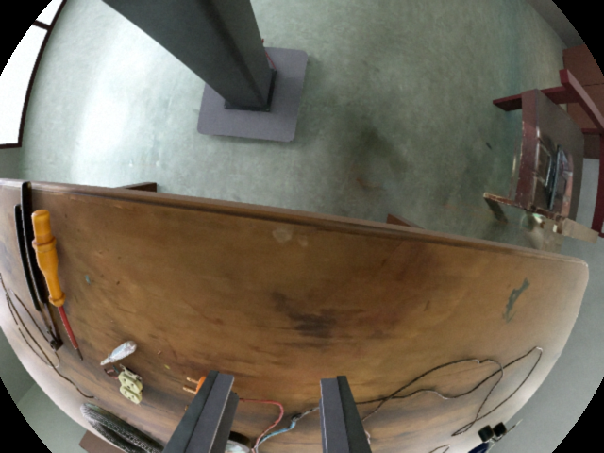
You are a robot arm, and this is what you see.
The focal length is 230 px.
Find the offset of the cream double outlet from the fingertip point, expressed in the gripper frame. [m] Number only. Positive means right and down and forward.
(-0.205, +0.146, +0.077)
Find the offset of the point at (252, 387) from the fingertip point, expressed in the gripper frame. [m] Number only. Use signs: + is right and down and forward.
(-0.041, +0.108, +0.094)
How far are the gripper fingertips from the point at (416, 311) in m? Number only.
0.143
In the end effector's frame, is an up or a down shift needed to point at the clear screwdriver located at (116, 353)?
down
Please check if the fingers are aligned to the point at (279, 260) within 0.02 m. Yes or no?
No.
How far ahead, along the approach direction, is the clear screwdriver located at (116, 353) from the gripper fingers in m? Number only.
0.076
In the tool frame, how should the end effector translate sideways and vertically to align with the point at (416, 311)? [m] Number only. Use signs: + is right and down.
(+0.114, +0.011)
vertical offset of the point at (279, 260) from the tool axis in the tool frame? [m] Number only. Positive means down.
-0.042
